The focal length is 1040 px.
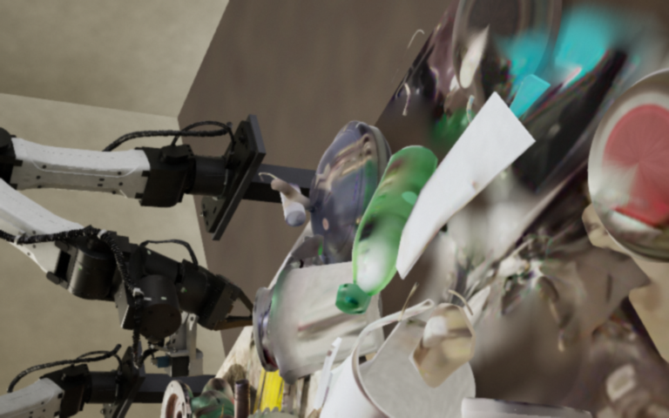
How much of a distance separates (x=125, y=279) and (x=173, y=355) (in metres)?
0.159

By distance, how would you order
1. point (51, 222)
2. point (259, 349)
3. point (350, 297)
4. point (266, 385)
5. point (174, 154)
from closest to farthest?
1. point (350, 297)
2. point (259, 349)
3. point (51, 222)
4. point (266, 385)
5. point (174, 154)

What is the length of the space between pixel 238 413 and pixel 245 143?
1.347 feet

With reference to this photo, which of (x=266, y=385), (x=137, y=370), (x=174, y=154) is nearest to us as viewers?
(x=266, y=385)

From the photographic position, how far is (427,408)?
1.114 meters

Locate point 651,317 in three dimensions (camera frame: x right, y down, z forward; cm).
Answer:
(25.5, 8.7, 84.2)

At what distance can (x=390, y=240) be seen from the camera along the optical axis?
42.99 inches

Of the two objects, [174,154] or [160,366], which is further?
[174,154]

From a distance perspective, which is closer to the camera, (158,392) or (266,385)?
(266,385)

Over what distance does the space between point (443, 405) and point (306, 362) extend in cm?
17.8

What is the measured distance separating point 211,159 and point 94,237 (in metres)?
0.342

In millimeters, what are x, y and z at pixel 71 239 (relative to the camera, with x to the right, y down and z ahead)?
(-328, 38, 1306)

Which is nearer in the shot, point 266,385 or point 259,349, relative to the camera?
point 259,349

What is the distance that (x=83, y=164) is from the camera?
1.479m

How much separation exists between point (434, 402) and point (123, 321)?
1.324 feet

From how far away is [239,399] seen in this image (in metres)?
1.394

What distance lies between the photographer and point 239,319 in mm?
1427

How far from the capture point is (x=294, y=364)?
1.188 metres

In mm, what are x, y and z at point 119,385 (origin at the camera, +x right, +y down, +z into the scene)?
(-412, 339, 2004)

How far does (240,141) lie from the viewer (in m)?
1.570

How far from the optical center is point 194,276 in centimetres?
136.6

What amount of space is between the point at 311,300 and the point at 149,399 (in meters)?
0.992

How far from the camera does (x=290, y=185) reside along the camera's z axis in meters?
1.234
